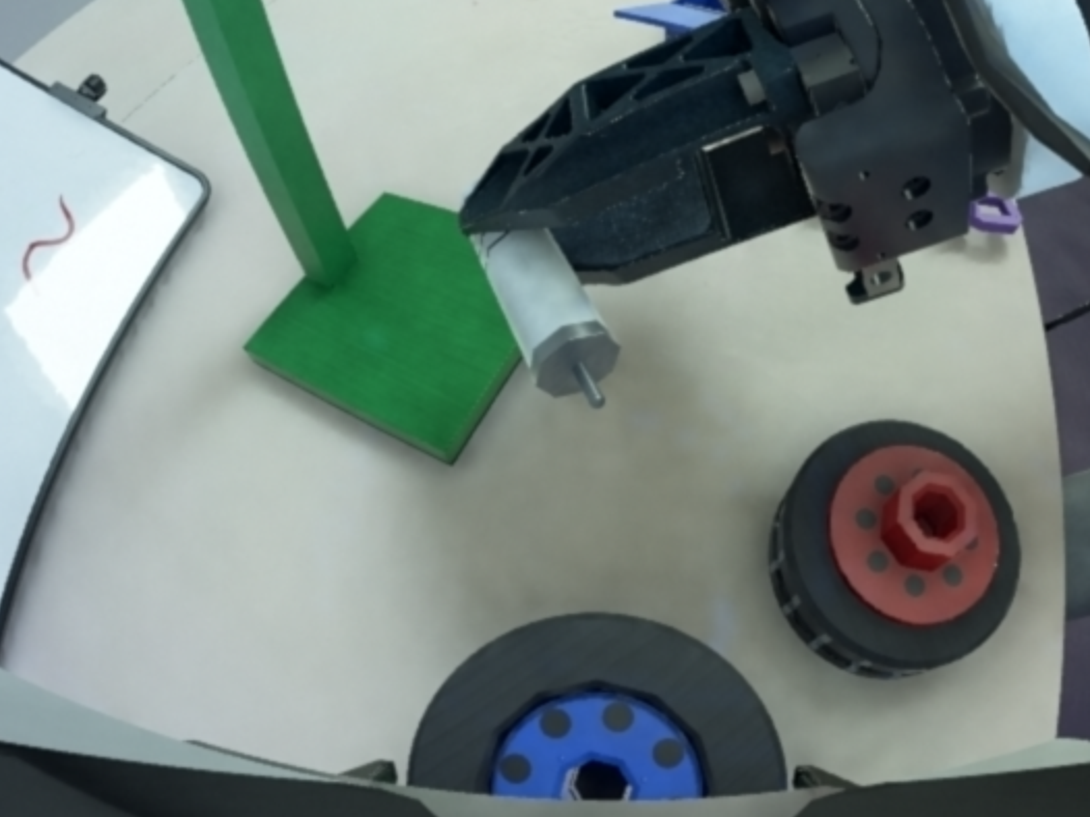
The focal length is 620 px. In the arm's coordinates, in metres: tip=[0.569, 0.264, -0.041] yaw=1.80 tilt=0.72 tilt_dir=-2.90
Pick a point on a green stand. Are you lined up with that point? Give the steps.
Green stand: at (376, 357)
Going straight down, the gripper lands at: (598, 776)
Error right in the image ~ -0.075 m
Error up in the image ~ 0.122 m
Image right, in the arm's axes = (cos(yaw), sin(yaw)) = (cos(1.80), sin(1.80)) = (-0.227, 0.974)
Image up, in the arm's axes = (-sin(yaw), cos(yaw)) = (-0.974, -0.227)
Move = error right * image right + error up * image up = -0.075 * (-0.227, 0.974) + 0.122 * (-0.974, -0.227) = (-0.102, -0.101) m
New position = tip + move = (0.569, 0.264) + (-0.102, -0.101) = (0.467, 0.163) m
Length of the move = sqrt((-0.102)**2 + (-0.101)**2) = 0.144 m
Lined up (within 0.02 m)? 0.144 >= 0.02, so no
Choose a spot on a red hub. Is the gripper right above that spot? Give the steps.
Red hub: at (910, 525)
Going straight down, the gripper lands at: (598, 776)
Error right in the image ~ 0.074 m
Error up in the image ~ 0.054 m
Image right, in the arm's axes = (cos(yaw), sin(yaw)) = (cos(1.80), sin(1.80)) = (-0.227, 0.974)
Image up, in the arm's axes = (-sin(yaw), cos(yaw)) = (-0.974, -0.227)
Move = error right * image right + error up * image up = 0.074 * (-0.227, 0.974) + 0.054 * (-0.974, -0.227) = (-0.069, 0.060) m
New position = tip + move = (0.569, 0.264) + (-0.069, 0.060) = (0.500, 0.324) m
Length of the move = sqrt((-0.069)**2 + 0.060**2) = 0.091 m
Lined up (within 0.02 m)? 0.091 >= 0.02, so no
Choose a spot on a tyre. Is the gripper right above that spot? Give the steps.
Tyre: at (832, 618)
Going straight down, the gripper lands at: (598, 776)
Error right in the image ~ 0.057 m
Error up in the image ~ 0.036 m
Image right, in the arm's axes = (cos(yaw), sin(yaw)) = (cos(1.80), sin(1.80)) = (-0.227, 0.974)
Image up, in the arm's axes = (-sin(yaw), cos(yaw)) = (-0.974, -0.227)
Move = error right * image right + error up * image up = 0.057 * (-0.227, 0.974) + 0.036 * (-0.974, -0.227) = (-0.048, 0.047) m
New position = tip + move = (0.569, 0.264) + (-0.048, 0.047) = (0.521, 0.311) m
Length of the move = sqrt((-0.048)**2 + 0.047**2) = 0.067 m
Lined up (within 0.02 m)? 0.067 >= 0.02, so no
